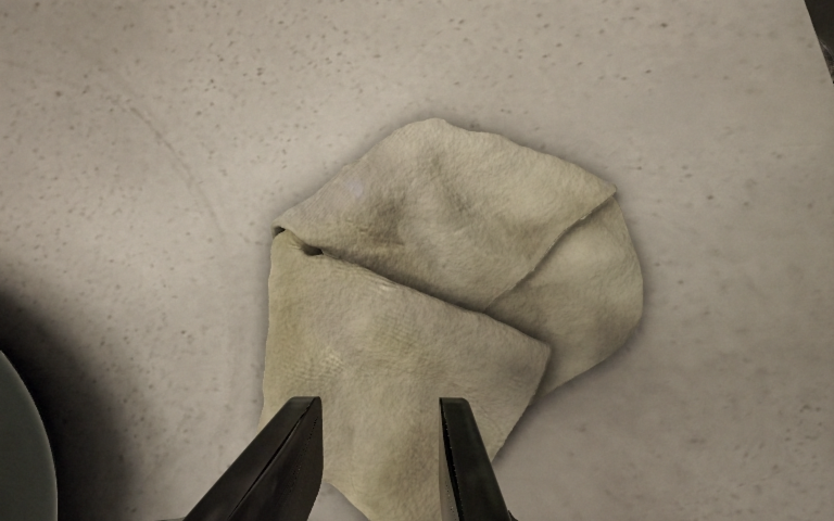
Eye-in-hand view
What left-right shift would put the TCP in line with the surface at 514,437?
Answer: Right 57 millimetres.
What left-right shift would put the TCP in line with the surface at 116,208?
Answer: Left 141 millimetres.
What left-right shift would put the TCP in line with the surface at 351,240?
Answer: Left 20 millimetres.
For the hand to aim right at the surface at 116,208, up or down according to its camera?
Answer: Up.
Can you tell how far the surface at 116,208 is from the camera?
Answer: 131 millimetres.
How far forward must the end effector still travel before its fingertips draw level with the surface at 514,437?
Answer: 66 millimetres.
